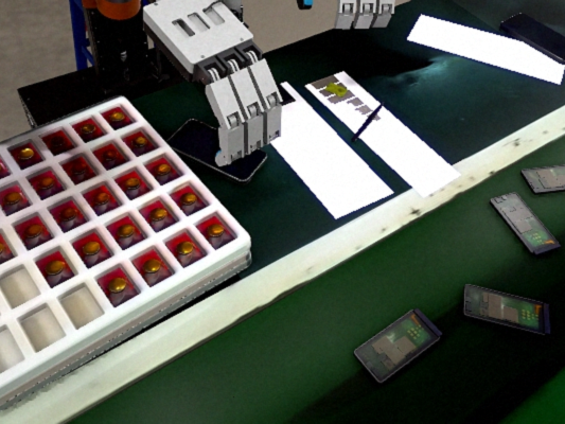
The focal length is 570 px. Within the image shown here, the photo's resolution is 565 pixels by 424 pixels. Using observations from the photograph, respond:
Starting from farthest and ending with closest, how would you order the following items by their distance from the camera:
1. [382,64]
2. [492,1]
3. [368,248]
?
[492,1] → [382,64] → [368,248]

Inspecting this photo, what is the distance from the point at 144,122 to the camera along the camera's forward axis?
891 millimetres

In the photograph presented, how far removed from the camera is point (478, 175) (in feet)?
3.098

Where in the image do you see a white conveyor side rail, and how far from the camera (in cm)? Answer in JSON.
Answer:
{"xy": [341, 246], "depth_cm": 82.9}

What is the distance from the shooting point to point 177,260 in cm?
74.3

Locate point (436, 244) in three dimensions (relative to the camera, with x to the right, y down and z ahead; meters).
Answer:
(0.230, 0.048, 0.854)

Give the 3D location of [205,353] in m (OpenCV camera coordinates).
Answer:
(-0.097, 0.178, 0.713)

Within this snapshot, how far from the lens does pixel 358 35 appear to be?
46.12 inches

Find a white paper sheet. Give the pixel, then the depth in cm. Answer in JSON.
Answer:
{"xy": [455, 35], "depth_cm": 119.7}

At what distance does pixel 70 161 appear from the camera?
834mm

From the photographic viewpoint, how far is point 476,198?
0.919 meters

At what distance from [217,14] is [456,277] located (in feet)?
1.623

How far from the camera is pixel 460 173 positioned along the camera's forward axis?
944 mm

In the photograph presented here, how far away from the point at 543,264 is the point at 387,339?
0.286 metres

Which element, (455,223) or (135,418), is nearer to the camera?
(135,418)

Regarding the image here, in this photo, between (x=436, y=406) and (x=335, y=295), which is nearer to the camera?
(x=436, y=406)

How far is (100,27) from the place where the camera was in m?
1.405

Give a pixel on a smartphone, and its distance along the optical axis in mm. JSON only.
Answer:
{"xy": [536, 37], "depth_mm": 1197}

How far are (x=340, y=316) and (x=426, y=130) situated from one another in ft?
1.347

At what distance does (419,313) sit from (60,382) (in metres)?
0.461
